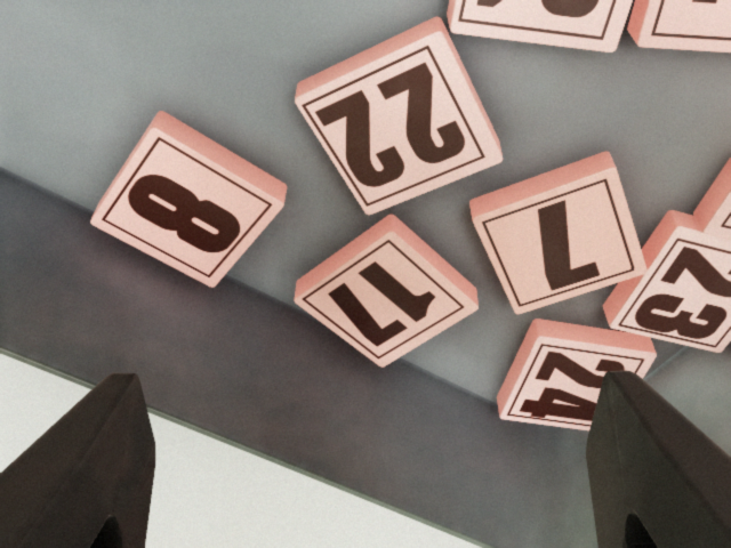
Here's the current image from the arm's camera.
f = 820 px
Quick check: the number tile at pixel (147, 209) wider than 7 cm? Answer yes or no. no
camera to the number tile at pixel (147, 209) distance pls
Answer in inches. 6.7 in
